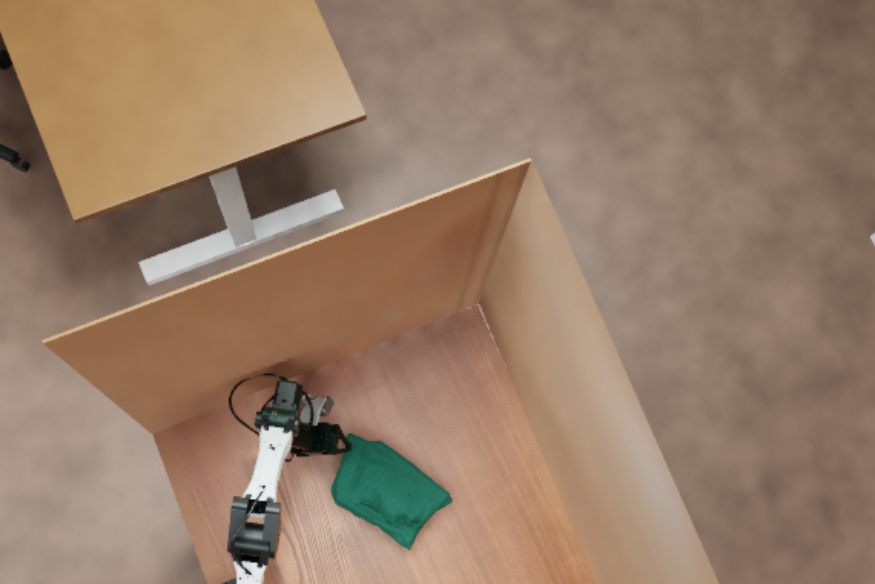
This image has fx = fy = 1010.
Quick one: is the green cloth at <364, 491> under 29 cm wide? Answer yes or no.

Yes.

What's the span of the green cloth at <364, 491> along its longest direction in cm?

24 cm.

